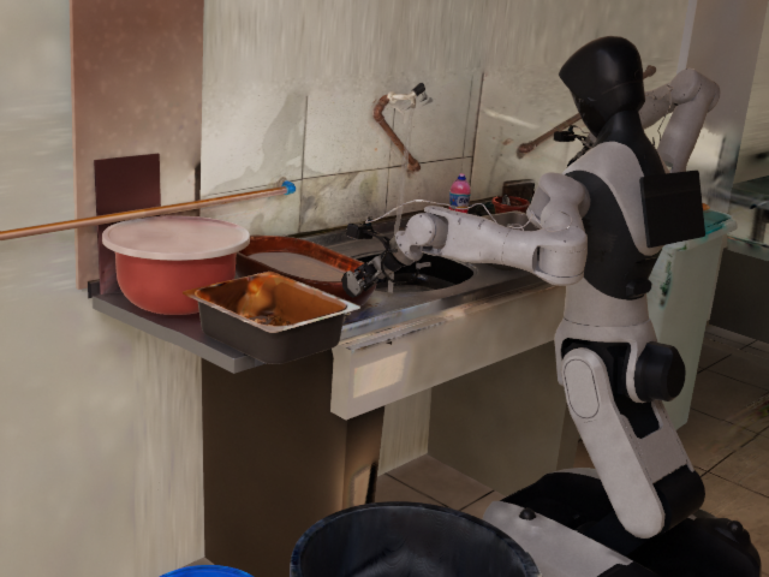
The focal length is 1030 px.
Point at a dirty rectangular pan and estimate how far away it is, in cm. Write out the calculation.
Pixel: (298, 311)
Edges: (194, 288), (337, 343)
Span in the image = √((337 − 194)² + (343 − 288)²) = 153 px
Actual span ≈ 35.8 cm
Distance = focal length × actual span / span in the image = 1030 × 35.8 / 153 = 241.0 cm
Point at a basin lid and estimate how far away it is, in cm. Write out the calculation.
Pixel: (142, 242)
Edges: (102, 238), (249, 238)
Span in the image = 249 − 102 = 147 px
Actual span ≈ 34.1 cm
Distance = focal length × actual span / span in the image = 1030 × 34.1 / 147 = 238.9 cm
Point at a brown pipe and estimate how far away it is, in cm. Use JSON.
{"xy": [280, 189], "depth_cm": 287.9}
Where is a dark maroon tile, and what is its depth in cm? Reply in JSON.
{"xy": [114, 180], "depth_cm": 253.1}
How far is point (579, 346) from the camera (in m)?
2.69
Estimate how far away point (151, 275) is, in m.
2.36
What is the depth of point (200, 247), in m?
2.38
